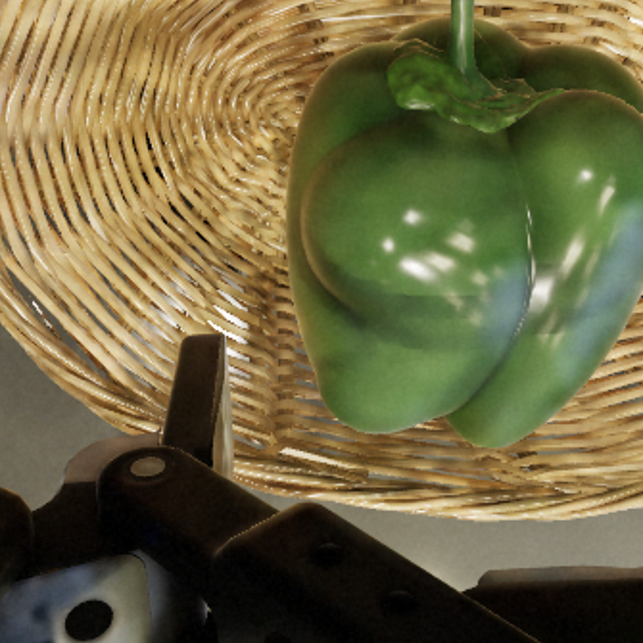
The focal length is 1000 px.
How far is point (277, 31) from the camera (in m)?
0.25
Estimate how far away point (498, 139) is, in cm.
18.9
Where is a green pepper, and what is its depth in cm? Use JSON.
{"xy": [438, 261], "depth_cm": 18.0}
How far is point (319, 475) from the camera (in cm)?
22.8
